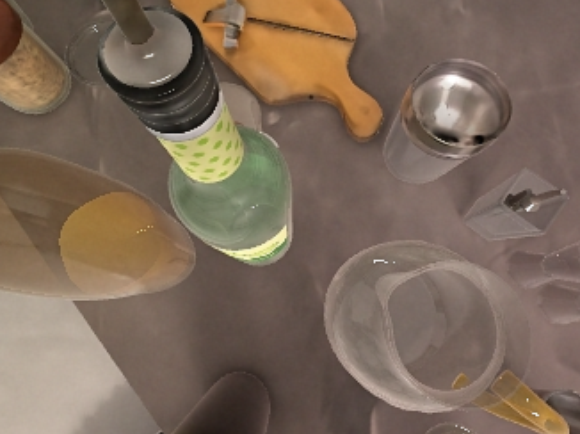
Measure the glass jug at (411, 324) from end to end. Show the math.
Actual size ~ 14.4 cm
Endpoints: (323, 307), (533, 348)
Size in pixels = sqrt((533 - 323)**2 + (348 - 307)**2) = 214 px
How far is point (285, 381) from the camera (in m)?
0.355
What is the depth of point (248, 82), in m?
0.432
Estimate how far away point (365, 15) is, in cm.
46.5
